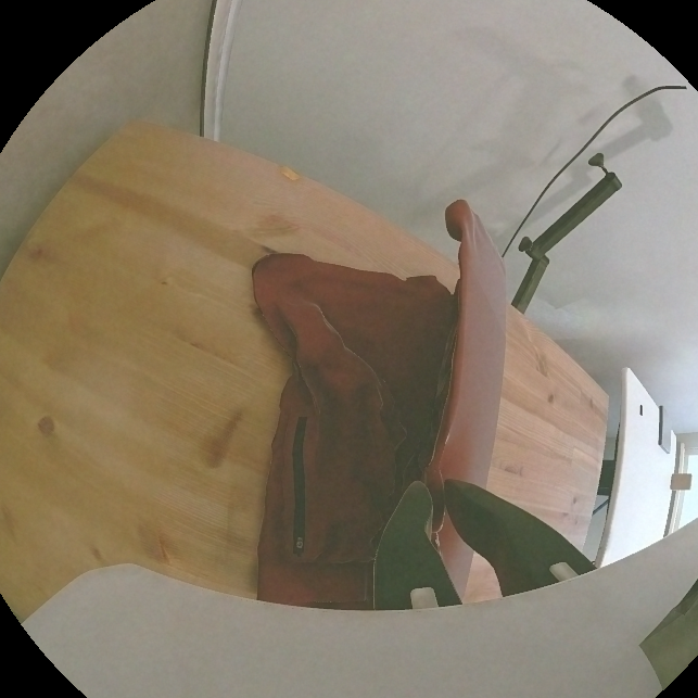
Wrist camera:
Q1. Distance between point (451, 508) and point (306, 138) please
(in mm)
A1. 766mm

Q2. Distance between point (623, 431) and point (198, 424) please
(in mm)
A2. 962mm

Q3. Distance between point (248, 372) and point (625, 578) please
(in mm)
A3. 310mm

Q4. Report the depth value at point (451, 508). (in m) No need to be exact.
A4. 0.12m

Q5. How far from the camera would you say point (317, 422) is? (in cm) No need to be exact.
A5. 27cm

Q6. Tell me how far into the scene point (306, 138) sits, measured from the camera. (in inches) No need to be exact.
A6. 23in

